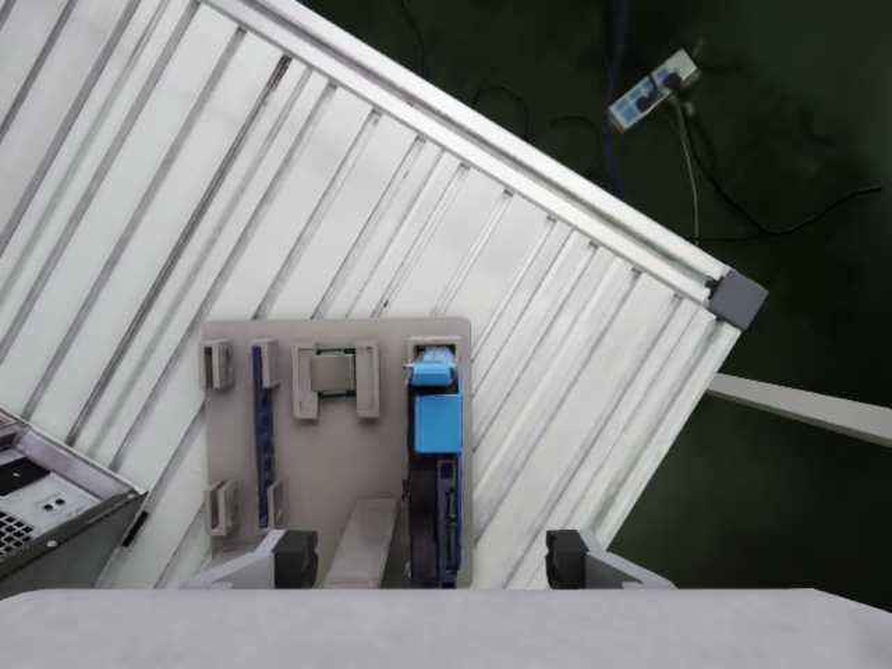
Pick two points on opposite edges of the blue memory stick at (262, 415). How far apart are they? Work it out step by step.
Actual size ≈ 13.1 cm
Endpoints: (260, 347), (267, 521)
Size in pixels = √((267 - 260)² + (521 - 347)²) = 174 px
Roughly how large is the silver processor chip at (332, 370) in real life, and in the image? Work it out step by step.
Actual size ≈ 3.7 cm
Endpoints: (332, 348), (334, 396)
Size in pixels = √((334 - 332)² + (396 - 348)²) = 48 px
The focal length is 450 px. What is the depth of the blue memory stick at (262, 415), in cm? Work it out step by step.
Distance from the camera = focal length × actual size / size in pixels = 450 × 13.1 / 174 = 33.9 cm
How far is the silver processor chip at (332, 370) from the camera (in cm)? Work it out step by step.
Distance from the camera = focal length × actual size / size in pixels = 450 × 3.7 / 48 = 34.7 cm
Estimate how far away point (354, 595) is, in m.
0.101
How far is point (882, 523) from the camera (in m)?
1.200
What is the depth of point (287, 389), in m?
0.354
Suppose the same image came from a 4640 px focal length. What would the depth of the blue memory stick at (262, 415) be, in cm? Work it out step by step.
Distance from the camera = focal length × actual size / size in pixels = 4640 × 13.1 / 174 = 349.3 cm
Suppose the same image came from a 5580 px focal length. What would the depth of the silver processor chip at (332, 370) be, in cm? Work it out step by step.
Distance from the camera = focal length × actual size / size in pixels = 5580 × 3.7 / 48 = 430.1 cm
